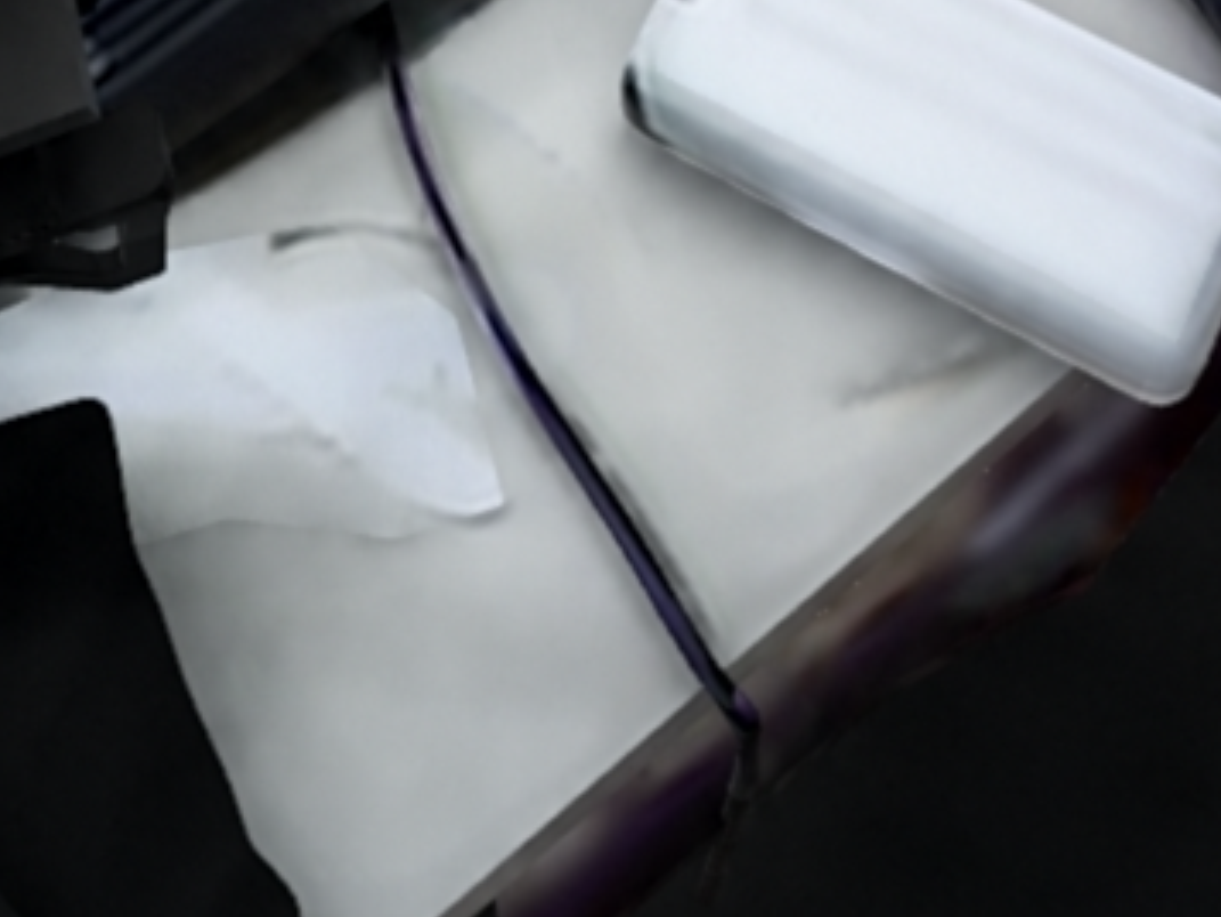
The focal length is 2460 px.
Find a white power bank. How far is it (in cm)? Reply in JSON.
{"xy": [1020, 203], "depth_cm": 56.7}
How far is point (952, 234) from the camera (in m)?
0.566
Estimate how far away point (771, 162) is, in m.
0.576
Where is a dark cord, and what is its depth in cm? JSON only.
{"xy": [432, 193], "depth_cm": 59.3}
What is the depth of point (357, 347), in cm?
58.5
